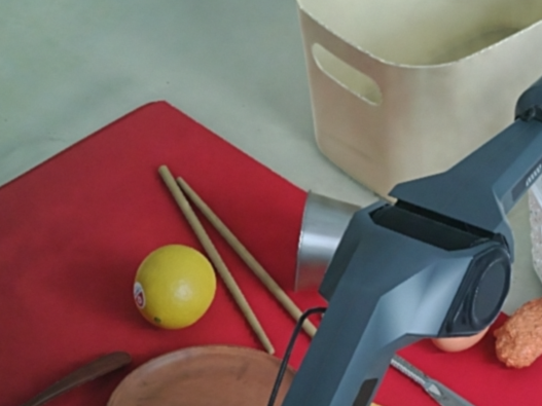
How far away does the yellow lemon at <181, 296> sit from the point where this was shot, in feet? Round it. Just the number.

9

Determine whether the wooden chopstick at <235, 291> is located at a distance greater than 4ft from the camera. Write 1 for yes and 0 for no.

1

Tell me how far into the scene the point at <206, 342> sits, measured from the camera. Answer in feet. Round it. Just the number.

9

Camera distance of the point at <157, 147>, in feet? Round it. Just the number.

10

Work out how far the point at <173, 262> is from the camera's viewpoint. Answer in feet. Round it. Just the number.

9

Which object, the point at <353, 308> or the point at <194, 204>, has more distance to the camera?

point at <194, 204>

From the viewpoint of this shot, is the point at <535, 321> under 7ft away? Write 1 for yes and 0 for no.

0

